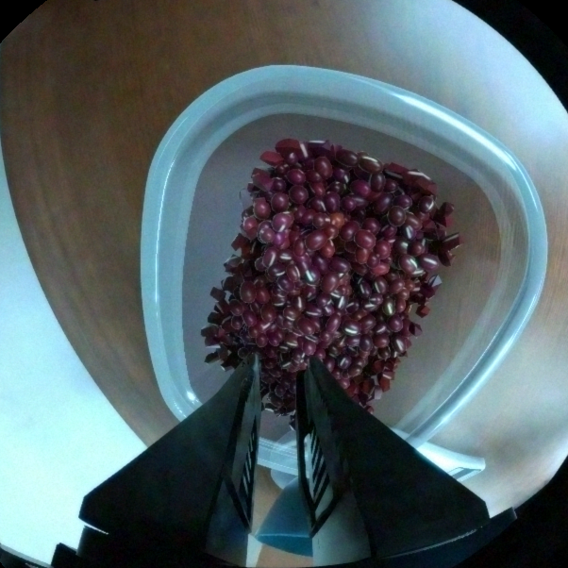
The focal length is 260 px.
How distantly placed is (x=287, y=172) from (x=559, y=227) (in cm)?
16.0

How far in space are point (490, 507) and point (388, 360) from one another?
0.52m

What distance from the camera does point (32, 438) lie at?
17.3cm

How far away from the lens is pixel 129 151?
0.14 meters

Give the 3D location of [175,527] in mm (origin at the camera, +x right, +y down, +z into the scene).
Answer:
(-14, 32, 22)

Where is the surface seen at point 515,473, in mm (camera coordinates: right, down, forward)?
(325, 253, 194)

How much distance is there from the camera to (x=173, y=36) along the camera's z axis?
0.316 ft

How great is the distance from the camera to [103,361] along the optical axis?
25.4 centimetres

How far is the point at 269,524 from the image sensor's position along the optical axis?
129mm

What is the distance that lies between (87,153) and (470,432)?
0.40 metres

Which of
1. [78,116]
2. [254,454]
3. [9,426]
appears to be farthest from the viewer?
[9,426]

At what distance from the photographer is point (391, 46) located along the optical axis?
8.3cm

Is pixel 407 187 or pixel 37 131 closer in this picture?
pixel 407 187

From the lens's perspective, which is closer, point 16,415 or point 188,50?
point 188,50

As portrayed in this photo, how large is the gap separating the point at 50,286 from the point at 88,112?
0.20 metres

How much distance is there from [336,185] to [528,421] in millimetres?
284

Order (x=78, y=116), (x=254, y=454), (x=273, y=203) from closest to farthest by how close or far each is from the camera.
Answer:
1. (x=254, y=454)
2. (x=273, y=203)
3. (x=78, y=116)

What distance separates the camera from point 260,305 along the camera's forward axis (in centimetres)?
12.1

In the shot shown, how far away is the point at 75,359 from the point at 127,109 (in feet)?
1.04

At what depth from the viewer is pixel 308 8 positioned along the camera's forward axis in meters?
0.08

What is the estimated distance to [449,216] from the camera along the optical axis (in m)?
0.09

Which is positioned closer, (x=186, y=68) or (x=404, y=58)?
(x=404, y=58)

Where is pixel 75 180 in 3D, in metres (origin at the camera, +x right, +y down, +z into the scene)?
(-0.163, -0.085, 0.153)
